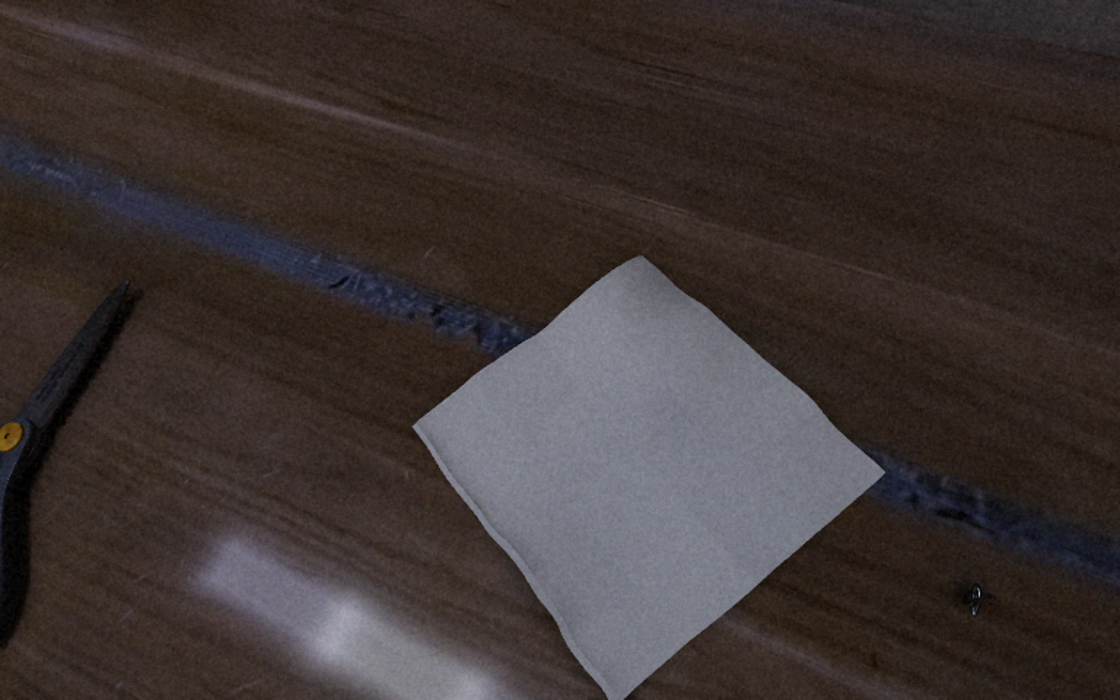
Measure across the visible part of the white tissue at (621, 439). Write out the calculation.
Physical span ≈ 14.6 cm
Edges: (533, 335), (751, 590)
Apparent span = √((751 − 533)² + (590 − 335)²) = 335 px
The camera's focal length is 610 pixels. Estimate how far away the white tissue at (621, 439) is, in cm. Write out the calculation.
Depth = focal length × physical span / apparent span = 610 × 14.6 / 335 = 26.6 cm
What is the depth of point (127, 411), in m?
0.310
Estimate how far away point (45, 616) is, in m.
0.275
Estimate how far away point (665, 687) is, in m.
0.237
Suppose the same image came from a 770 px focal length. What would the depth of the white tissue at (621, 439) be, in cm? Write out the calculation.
Depth = focal length × physical span / apparent span = 770 × 14.6 / 335 = 33.6 cm
